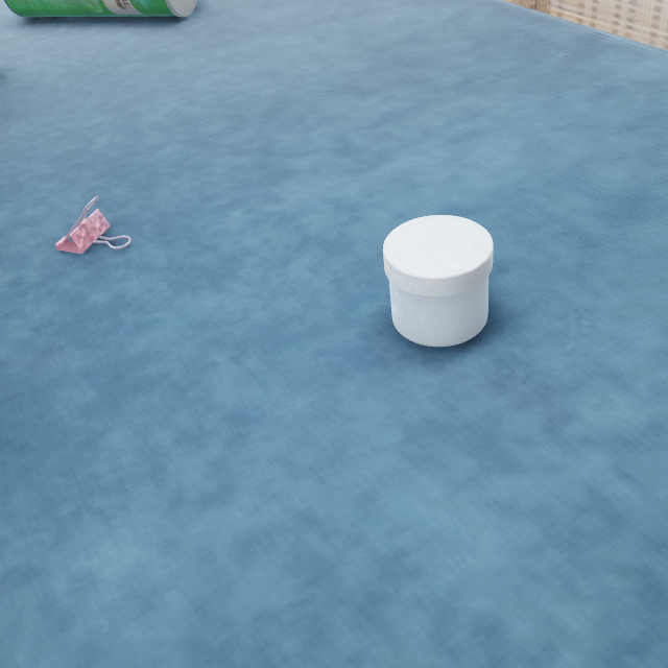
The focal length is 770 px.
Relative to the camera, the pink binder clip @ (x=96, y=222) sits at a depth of 503 mm.
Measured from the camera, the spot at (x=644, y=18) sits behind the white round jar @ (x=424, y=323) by 646 mm.
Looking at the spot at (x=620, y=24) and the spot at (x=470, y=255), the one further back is the spot at (x=620, y=24).
